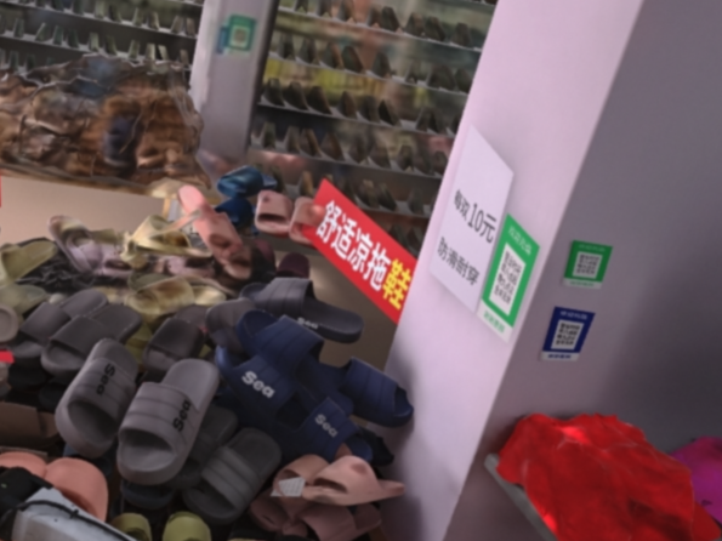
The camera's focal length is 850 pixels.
Question: In this photo, does the spot at x=195, y=456 lie less than 0.7 metres from the point the shot was taken from? Write 1 for yes and 0 for no.
Answer: 0

Question: How far is the spot at x=72, y=427 away from the spot at x=259, y=212? Answer in meters. Round it. Reply in plain English.
Answer: Somewhere around 1.0 metres.

Question: Depth to the spot at x=249, y=482, please. Answer in meters. Round it. Reply in plain English.
Answer: 1.5 metres.

Question: Of the spot at x=262, y=451 and the spot at x=259, y=212, which one is farther from the camera? Reply in plain English.
Answer: The more distant is the spot at x=259, y=212.

Question: Kindly provide the distance between the spot at x=249, y=482 and the spot at x=669, y=476. Answer in meters. Round it. Reply in plain English.
Answer: ~0.7 metres

Question: What distance separates the spot at x=262, y=451 from the spot at x=145, y=400? Answer in meters. Round it. Reply in plain English.
Answer: It comes to 0.3 metres.

Question: Let me know the depth of the spot at x=669, y=476. Answer in meters. Round it. Reply in plain English.
Answer: I'd estimate 1.4 metres.

Question: Please report the distance between the lens and the spot at x=145, y=400. Answer in meters. Round it. Reply in plain English.
Answer: About 1.5 metres from the camera.

